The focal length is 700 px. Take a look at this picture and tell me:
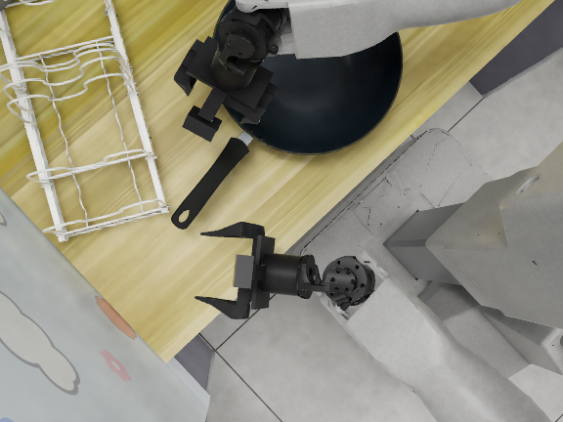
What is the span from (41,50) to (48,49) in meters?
0.01

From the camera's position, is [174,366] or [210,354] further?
[210,354]

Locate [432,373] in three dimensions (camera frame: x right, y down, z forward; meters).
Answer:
(0.187, 0.201, 0.862)

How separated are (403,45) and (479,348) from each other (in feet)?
2.22

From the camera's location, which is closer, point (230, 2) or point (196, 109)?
point (196, 109)

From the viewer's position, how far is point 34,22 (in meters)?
1.16

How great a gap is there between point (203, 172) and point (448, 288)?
2.241 ft

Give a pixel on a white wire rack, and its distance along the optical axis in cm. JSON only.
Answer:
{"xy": [33, 132], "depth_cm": 111.8}

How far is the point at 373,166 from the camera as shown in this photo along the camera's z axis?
46.94 inches

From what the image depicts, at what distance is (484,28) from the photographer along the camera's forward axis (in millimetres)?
1220

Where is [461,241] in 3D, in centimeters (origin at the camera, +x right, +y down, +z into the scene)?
(26.6, 4.5, 102.7)

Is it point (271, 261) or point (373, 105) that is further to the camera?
point (373, 105)

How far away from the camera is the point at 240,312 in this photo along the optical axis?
96.5 centimetres

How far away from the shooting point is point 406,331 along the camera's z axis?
87.8cm

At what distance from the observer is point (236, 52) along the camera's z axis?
0.83 m

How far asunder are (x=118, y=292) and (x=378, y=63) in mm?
572

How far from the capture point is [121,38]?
1.14m

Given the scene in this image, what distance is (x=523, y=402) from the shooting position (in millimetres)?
836
